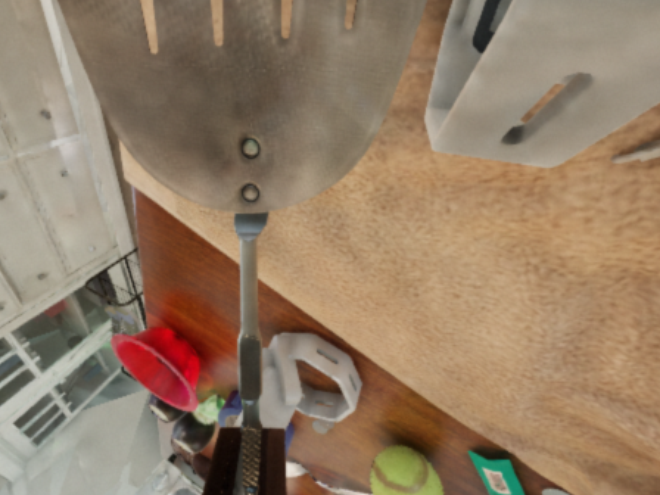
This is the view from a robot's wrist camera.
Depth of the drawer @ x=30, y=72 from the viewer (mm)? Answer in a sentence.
The depth is 881mm.
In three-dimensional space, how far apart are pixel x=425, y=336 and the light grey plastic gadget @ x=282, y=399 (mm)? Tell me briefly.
Just about 125mm.
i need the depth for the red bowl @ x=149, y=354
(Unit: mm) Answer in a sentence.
Its depth is about 404mm.
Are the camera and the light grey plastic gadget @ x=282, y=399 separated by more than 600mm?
No
